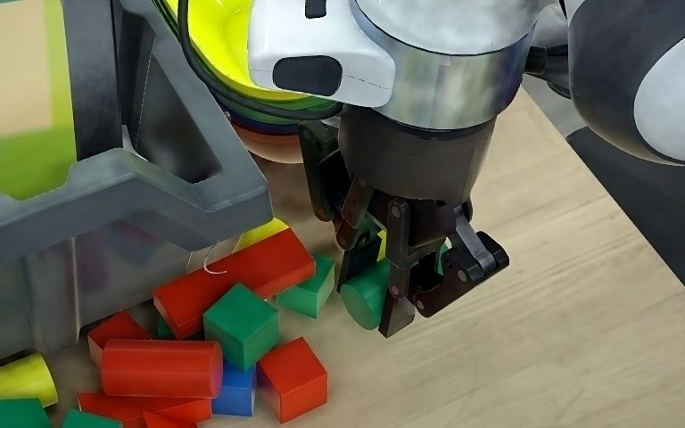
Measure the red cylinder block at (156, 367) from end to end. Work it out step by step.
Actual span: about 6.5 cm
Opposite edges: (100, 366), (222, 370)
Apparent span = sqrt((222 - 100)^2 + (370 - 366)^2) = 122 px
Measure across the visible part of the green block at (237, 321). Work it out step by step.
Actual span: about 4.1 cm
Opposite edges: (217, 301), (267, 351)
Apparent span = sqrt((267 - 217)^2 + (351 - 301)^2) = 71 px
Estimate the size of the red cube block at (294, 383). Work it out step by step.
Actual span: about 4.0 cm
Opposite edges: (276, 348), (308, 411)
Apparent span = sqrt((308 - 276)^2 + (411 - 348)^2) = 71 px
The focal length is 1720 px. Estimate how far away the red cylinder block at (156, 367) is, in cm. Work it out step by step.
Depth = focal length * actual span / apparent span = 1720 * 6.5 / 122 = 91.6 cm
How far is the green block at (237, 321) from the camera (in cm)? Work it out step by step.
Depth = focal length * actual span / apparent span = 1720 * 4.1 / 71 = 99.3 cm
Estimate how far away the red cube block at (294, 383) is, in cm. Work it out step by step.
Depth = focal length * actual span / apparent span = 1720 * 4.0 / 71 = 96.9 cm
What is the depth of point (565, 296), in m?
1.01
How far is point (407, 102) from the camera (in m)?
0.78
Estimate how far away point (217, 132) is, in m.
0.92
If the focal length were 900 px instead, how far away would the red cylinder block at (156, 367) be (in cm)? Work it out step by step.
Depth = focal length * actual span / apparent span = 900 * 6.5 / 122 = 48.0 cm
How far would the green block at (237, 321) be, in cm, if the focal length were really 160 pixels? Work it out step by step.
Depth = focal length * actual span / apparent span = 160 * 4.1 / 71 = 9.2 cm
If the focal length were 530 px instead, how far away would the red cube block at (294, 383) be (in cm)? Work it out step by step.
Depth = focal length * actual span / apparent span = 530 * 4.0 / 71 = 29.9 cm
